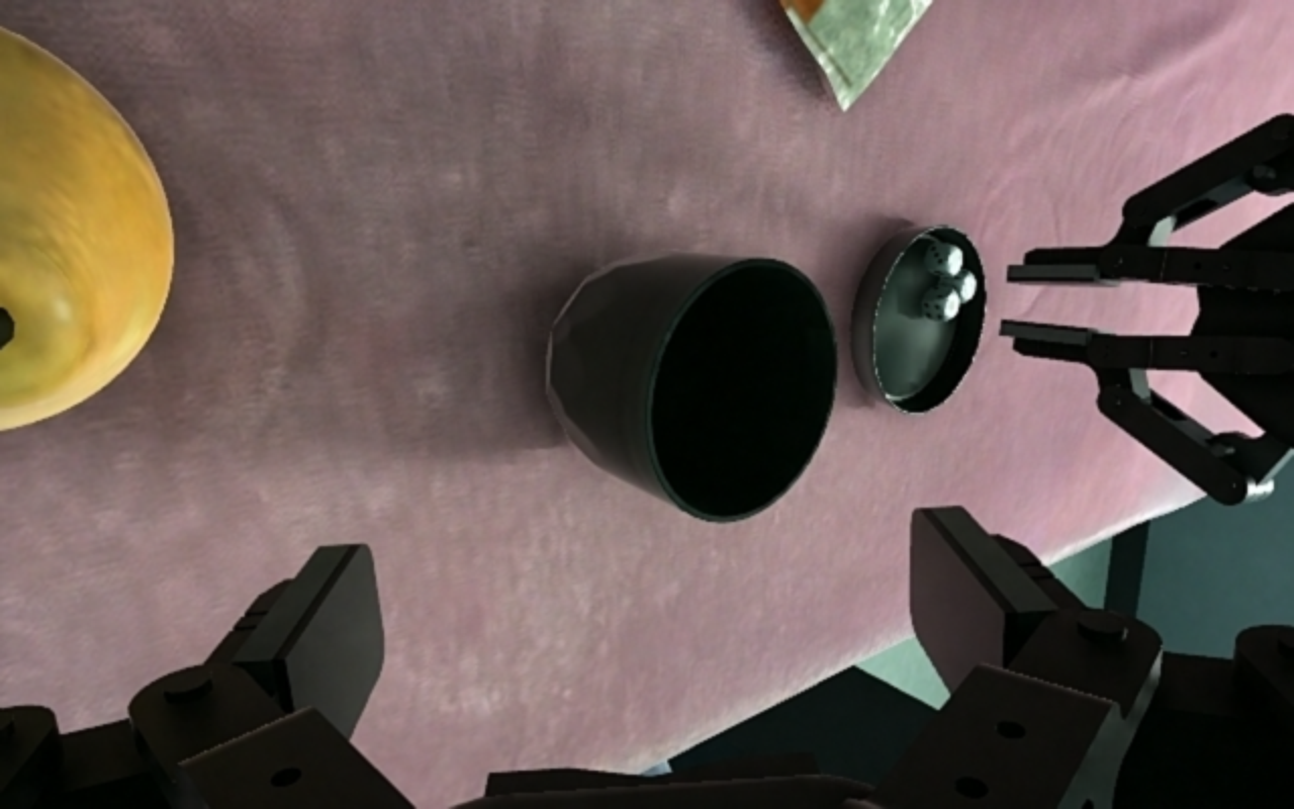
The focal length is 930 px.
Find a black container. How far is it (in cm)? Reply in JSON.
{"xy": [648, 344], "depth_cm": 24.0}
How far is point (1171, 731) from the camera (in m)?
0.10
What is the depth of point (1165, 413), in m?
0.35
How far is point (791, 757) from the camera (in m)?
0.09
